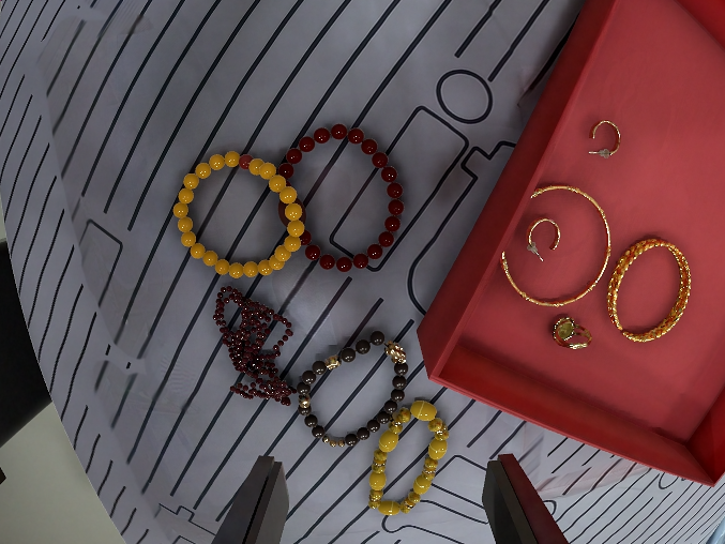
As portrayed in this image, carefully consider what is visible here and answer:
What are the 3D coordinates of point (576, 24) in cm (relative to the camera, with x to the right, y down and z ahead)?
(10.5, -12.4, 15.6)

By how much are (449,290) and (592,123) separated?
4.43 inches

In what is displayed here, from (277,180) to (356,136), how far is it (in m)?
0.040

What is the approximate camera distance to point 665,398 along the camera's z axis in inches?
8.23

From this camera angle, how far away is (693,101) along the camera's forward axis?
0.163 metres

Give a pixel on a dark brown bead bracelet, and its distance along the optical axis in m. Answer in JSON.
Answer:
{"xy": [312, 377], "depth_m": 0.199}

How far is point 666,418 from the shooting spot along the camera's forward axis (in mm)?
213

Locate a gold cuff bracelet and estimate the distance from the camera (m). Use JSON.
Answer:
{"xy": [644, 246], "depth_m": 0.177}

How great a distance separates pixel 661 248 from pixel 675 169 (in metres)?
0.046

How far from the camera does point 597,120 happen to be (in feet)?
0.560

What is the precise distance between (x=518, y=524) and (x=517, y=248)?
0.467 feet

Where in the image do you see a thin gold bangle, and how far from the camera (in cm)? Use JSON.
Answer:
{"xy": [511, 281], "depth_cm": 18.8}

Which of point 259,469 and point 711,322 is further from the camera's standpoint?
point 711,322

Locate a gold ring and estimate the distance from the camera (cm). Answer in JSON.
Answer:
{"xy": [560, 334], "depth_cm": 19.4}

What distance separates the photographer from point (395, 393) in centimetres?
20.7

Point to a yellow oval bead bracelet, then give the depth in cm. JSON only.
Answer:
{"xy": [436, 423], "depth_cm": 20.4}

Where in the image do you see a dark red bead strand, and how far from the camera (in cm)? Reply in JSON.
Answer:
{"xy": [239, 335], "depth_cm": 19.8}

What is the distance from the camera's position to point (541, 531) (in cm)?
6.5

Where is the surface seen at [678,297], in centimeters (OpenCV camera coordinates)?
(18.7, 1.4, 19.0)

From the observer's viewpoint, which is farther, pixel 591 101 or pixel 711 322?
pixel 711 322

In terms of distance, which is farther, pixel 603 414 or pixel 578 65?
pixel 603 414

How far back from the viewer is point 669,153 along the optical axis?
0.172 meters

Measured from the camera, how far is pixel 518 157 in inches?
6.38
